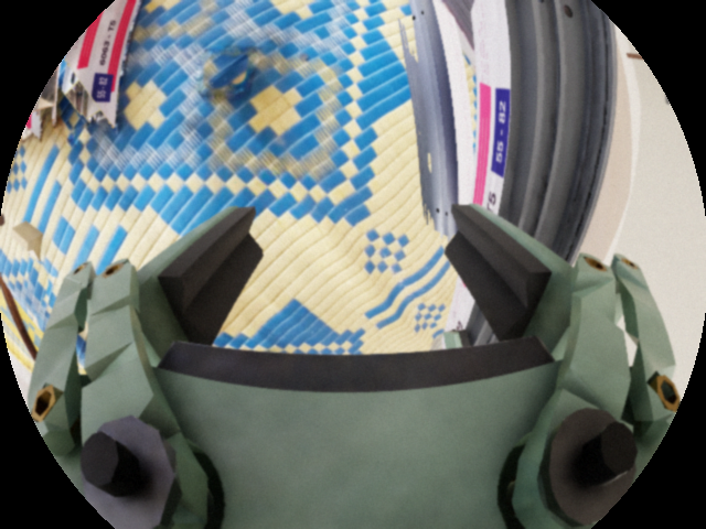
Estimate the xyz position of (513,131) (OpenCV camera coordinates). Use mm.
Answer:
(79, -65, 90)

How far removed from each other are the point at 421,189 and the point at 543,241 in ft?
0.778

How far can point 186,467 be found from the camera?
1.1cm

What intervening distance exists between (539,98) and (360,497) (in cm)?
13.5

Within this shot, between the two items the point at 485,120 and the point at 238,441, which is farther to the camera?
the point at 485,120

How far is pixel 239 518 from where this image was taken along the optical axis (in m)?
0.010

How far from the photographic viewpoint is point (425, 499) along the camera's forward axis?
1.2cm

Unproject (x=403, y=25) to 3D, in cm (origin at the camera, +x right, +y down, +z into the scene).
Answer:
(6.9, -32.8, 21.8)

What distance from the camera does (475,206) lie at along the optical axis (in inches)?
3.20

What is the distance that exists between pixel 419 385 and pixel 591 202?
0.466 ft

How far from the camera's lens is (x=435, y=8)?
17.8cm

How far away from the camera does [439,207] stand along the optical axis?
34.9cm

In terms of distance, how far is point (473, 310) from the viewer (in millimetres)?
171

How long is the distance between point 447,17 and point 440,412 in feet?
1.306

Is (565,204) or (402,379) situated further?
(565,204)

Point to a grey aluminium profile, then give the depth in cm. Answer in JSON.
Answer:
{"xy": [451, 181], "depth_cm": 30.4}

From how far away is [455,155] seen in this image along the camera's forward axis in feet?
0.942

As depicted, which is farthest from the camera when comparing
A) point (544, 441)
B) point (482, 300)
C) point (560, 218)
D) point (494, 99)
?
point (560, 218)
